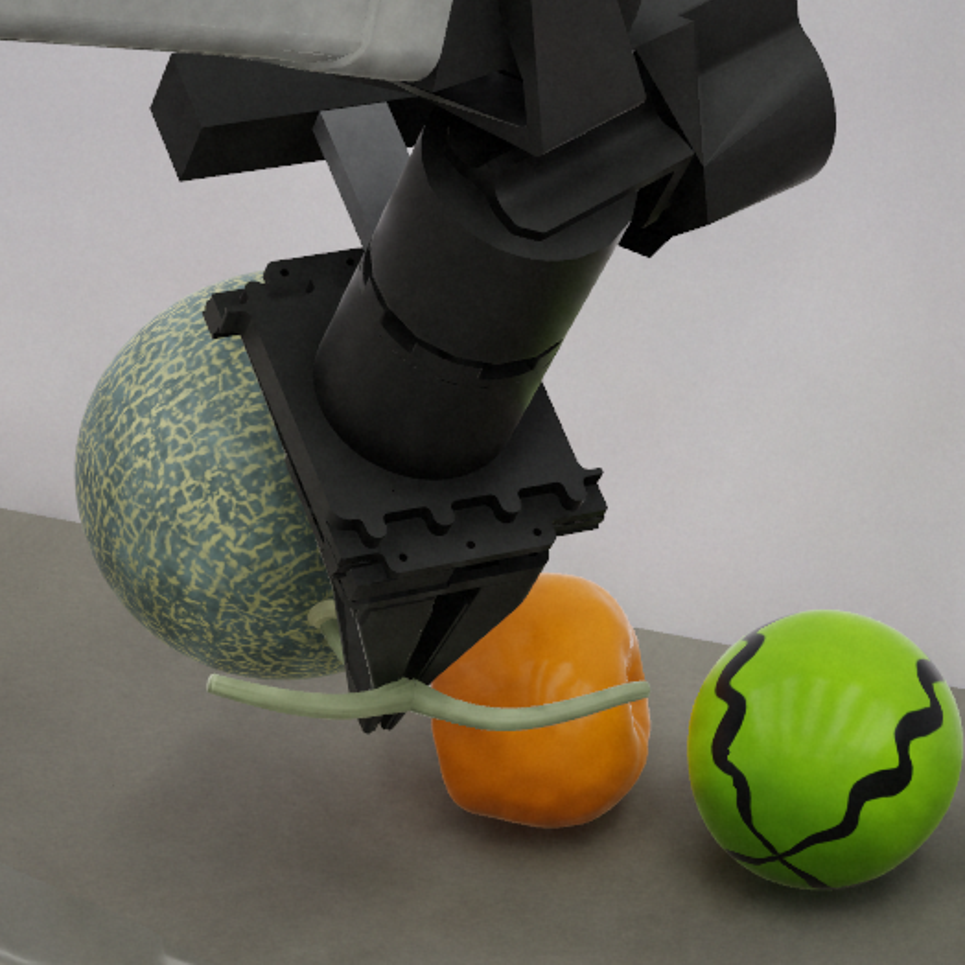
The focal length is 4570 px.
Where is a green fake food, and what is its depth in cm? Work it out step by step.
Location: (840, 759)
Opposite edges: (825, 610), (825, 889)
Size in the image = 889 − 610 = 279 px
Physical size ≈ 8.5 cm
Distance from the camera = focal length × physical size / size in the image = 4570 × 8.5 / 279 = 139.2 cm
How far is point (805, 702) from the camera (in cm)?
136.4
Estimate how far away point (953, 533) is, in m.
1.527
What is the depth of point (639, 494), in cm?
156.6
